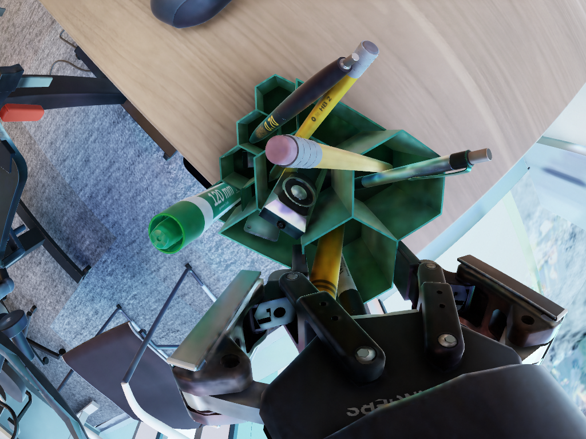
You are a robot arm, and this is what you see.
Relative to the camera, the retractable pen at <439, 163> is deeper than the yellow pencil at <284, 152> by 6.8cm.
distance from the retractable pen at <439, 163> to the dark pen at <309, 95> is roughly 7.3cm
Comparing how far the chair at <154, 403> and the point at <250, 84> are from the camera, the nearer is the point at <250, 84>.
The green marker at <218, 204> lies at a distance from the chair at <154, 403> of about 110.9cm.
The green marker at <218, 204> and the point at <444, 331> differ in depth, and the closer of them is the point at <444, 331>.
